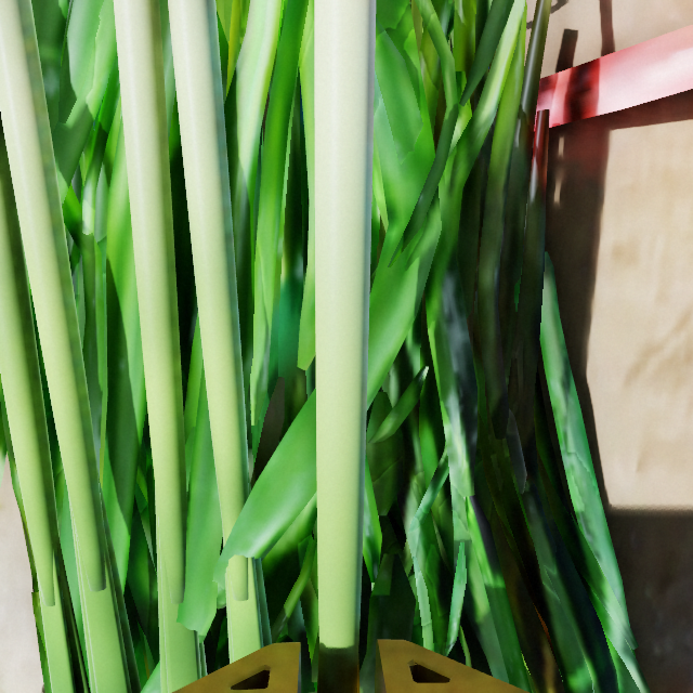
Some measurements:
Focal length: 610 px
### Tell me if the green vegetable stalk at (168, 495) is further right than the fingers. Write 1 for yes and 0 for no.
0

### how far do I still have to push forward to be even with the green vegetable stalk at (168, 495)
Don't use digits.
Twenty-seven millimetres.

